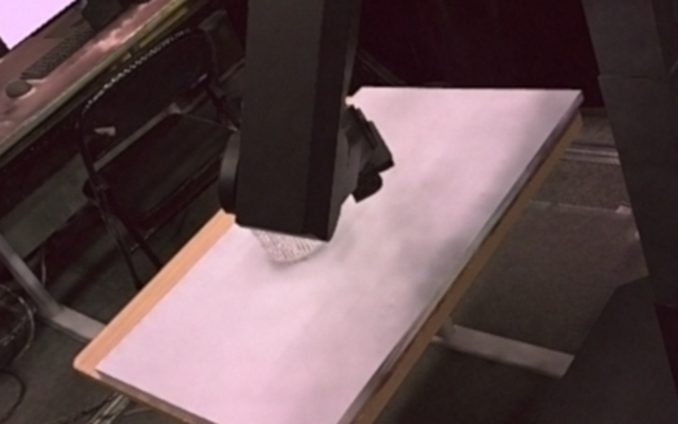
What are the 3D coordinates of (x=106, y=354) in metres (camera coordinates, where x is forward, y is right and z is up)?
(1.462, -0.399, -0.245)

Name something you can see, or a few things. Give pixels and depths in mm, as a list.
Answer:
- folding chair [164,192]: 2285 mm
- white rectangular slab [246,335]: 1317 mm

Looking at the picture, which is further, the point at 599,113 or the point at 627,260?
the point at 599,113

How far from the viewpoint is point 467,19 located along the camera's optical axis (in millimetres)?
2536

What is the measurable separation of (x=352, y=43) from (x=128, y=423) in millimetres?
1758

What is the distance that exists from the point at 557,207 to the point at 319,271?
1.07 meters

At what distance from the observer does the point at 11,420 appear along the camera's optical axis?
8.101ft

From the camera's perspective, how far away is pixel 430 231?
1.34 meters

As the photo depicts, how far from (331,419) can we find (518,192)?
1.620 feet

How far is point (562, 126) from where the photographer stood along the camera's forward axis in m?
1.44

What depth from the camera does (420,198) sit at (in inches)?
55.79

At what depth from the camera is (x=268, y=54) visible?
728 mm

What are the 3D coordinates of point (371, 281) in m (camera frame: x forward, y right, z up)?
(1.301, 0.049, -0.106)

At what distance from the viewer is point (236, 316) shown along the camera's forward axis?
4.477 ft

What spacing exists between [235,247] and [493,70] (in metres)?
1.32

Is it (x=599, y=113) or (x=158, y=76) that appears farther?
(x=599, y=113)

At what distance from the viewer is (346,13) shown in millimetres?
722

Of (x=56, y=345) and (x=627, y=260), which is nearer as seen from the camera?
(x=627, y=260)
